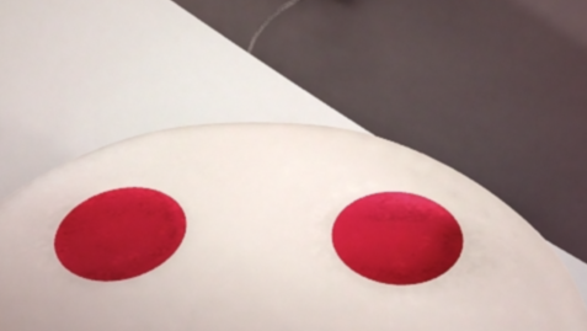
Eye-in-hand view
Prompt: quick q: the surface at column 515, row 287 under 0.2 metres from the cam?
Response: Yes

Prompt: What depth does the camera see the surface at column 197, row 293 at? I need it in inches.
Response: Roughly 3 inches from the viewpoint.

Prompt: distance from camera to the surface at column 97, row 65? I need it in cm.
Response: Looks like 22 centimetres.

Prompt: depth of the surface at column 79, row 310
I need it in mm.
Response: Close to 81 millimetres.

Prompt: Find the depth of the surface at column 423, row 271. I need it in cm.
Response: That's 9 centimetres.

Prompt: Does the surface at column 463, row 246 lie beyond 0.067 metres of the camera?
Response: Yes

